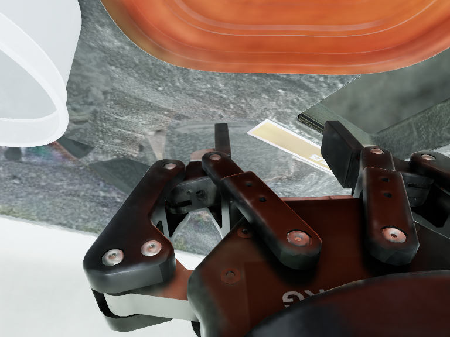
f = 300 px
Need the left-right offset of the spot at pixel (275, 173) wrt the fingertips.
A. right: 39 millimetres
B. left: 39 millimetres

A

Along the approach direction, how far is the spot at pixel (146, 75) past the fingertips?
A. 18 millimetres
B. 184 millimetres
C. 40 millimetres
D. 85 millimetres

D

Is the spot at pixel (70, 320) left or right of the robot hand?
A. right
B. left

B

You're trying to reach the spot at pixel (146, 75). Move left or right?
A. right
B. left

B

Moving forward 40 millimetres along where it's aimed, does the hand stay short of the spot at pixel (70, 320)?
A. No
B. Yes

A

